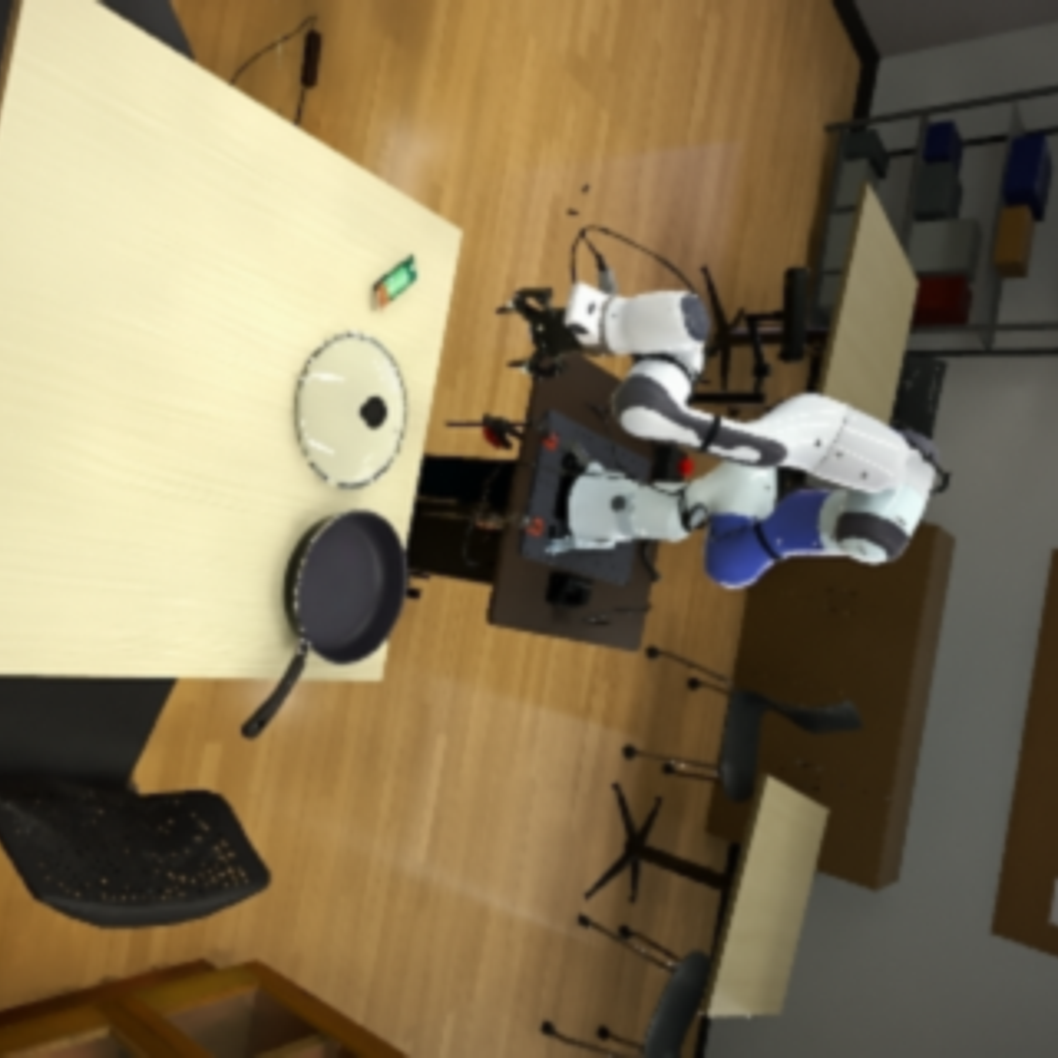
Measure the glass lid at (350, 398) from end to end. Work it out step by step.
Actual size ≈ 27.1 cm
Edges: (350, 334), (350, 488)
Size in the image = 488 − 334 = 154 px
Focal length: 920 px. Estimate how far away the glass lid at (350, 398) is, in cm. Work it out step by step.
Depth = focal length × actual size / size in the image = 920 × 27.1 / 154 = 161.9 cm
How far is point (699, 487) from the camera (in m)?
1.747
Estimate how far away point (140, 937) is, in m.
2.309
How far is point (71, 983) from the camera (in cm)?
217.4
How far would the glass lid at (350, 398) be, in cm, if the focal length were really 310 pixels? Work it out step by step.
Depth = focal length × actual size / size in the image = 310 × 27.1 / 154 = 54.6 cm
